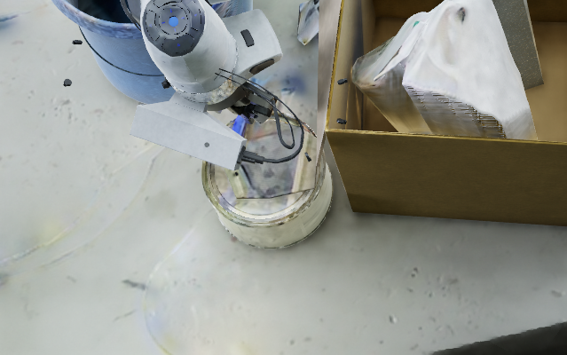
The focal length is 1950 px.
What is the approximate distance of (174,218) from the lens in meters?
2.50

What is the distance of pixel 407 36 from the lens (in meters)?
2.25

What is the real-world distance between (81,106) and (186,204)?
0.20 meters

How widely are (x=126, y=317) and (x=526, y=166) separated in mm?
559

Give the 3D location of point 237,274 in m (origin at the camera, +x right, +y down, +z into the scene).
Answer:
(-0.058, 0.123, 2.466)

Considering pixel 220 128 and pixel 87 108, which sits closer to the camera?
pixel 220 128

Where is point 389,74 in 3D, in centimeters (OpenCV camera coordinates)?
(12.3, -12.0, 226.1)

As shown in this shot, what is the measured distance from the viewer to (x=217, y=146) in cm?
222.1

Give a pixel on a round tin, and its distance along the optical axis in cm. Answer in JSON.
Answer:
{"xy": [303, 226], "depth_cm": 243.5}

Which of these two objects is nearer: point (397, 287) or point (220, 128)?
point (220, 128)

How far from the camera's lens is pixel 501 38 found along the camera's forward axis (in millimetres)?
2248

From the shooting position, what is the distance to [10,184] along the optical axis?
255.6 cm

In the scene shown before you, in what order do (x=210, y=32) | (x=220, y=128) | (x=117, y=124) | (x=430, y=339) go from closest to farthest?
(x=210, y=32) → (x=220, y=128) → (x=430, y=339) → (x=117, y=124)

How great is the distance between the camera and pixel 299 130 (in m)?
2.42

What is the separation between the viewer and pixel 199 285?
246.8cm

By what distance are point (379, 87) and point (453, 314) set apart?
315 millimetres

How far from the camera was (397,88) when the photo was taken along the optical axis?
2294 mm

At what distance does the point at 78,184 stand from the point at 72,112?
0.10m
